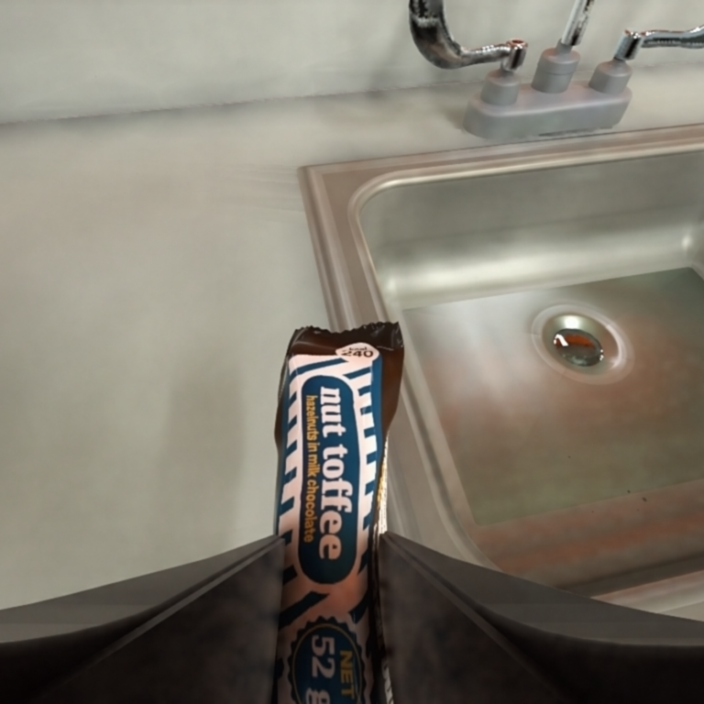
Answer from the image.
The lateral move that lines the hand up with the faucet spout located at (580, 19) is 18.9 cm to the right.
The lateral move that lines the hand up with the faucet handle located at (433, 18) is 6.5 cm to the right.
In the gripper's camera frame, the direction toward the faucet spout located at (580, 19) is up.
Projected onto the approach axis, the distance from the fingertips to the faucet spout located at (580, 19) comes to 32.2 cm.
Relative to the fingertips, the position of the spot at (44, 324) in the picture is higher.
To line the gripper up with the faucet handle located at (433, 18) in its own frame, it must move 18.6 cm up.
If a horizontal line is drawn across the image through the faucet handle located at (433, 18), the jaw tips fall below it.
